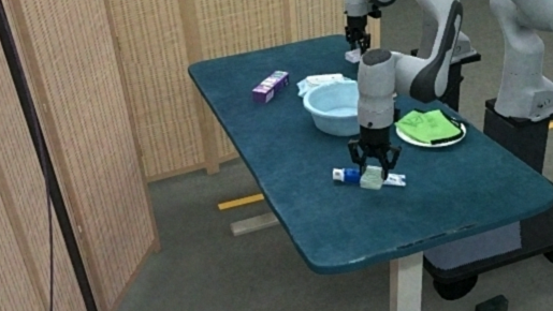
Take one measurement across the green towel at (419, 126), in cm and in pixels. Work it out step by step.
Physical size ~ 19.4 cm
Opposite edges: (395, 125), (460, 128)
Size in pixels = sqrt((460 - 395)**2 + (128 - 125)**2) = 65 px
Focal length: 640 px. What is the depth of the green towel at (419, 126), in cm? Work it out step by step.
Distance from the camera = focal length * physical size / size in pixels = 640 * 19.4 / 65 = 191.0 cm
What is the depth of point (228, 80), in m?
2.444
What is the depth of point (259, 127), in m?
2.100
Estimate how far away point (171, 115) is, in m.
3.058
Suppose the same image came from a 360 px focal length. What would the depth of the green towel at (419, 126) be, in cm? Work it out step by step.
Distance from the camera = focal length * physical size / size in pixels = 360 * 19.4 / 65 = 107.4 cm
